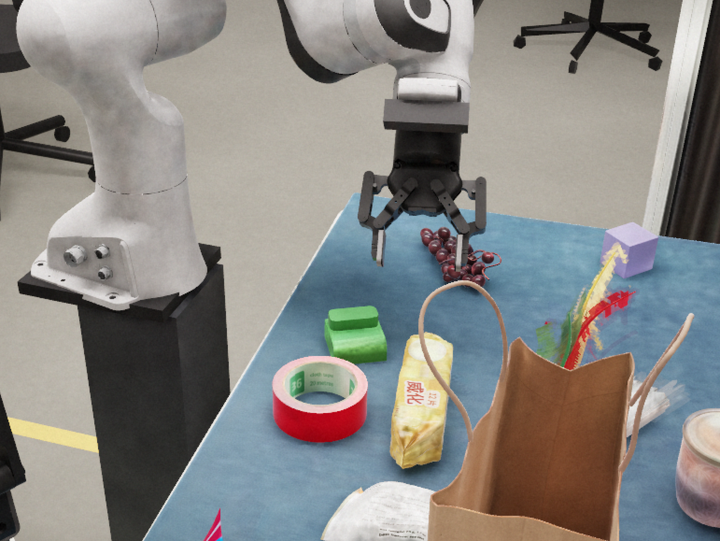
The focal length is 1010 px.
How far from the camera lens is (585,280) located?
4.432 ft

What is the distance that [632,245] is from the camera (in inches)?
52.51

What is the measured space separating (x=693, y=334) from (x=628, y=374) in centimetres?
53.9

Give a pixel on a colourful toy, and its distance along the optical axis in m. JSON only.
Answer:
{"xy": [578, 347], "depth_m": 1.001}

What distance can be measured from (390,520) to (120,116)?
553mm

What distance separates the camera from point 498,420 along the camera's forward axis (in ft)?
2.489

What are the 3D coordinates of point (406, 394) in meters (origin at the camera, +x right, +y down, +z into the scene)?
(0.048, 0.128, 1.042)

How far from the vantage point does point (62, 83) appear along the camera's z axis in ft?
3.603

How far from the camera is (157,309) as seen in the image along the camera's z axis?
4.056ft

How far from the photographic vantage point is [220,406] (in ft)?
4.760

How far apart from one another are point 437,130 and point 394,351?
0.272 metres

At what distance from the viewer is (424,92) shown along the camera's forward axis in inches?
42.24

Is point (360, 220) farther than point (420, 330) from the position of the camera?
Yes

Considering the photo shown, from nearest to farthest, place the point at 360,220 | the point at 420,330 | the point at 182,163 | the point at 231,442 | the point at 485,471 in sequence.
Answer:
the point at 420,330, the point at 485,471, the point at 231,442, the point at 360,220, the point at 182,163

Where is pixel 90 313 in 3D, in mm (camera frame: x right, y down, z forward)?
(-344, 55, 1294)

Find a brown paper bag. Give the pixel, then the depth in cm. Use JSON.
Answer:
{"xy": [558, 476], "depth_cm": 80.7}

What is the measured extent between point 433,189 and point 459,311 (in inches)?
8.57

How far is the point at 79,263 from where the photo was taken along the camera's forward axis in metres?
1.253

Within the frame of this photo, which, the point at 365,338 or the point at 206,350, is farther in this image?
the point at 206,350
